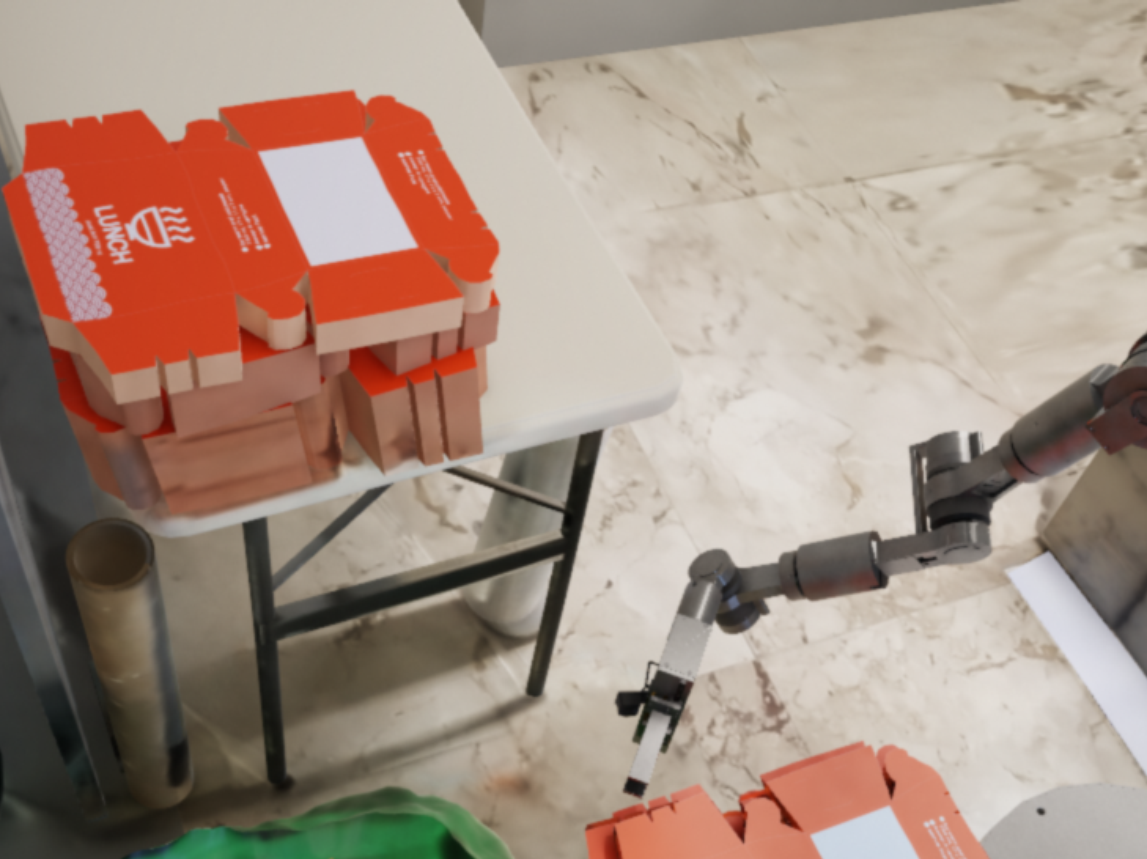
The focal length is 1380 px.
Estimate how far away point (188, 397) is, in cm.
126.1
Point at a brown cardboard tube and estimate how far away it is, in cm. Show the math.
Pixel: (121, 586)
Edge pixels: (96, 670), (172, 655)
Size in pixels = √((172 - 96)² + (670 - 655)²) = 77 px
Actual size ≈ 9.1 cm
Depth = focal length · actual size / size in pixels = 1380 · 9.1 / 77 = 163.1 cm
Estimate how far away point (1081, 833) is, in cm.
186.5
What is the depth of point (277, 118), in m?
1.40
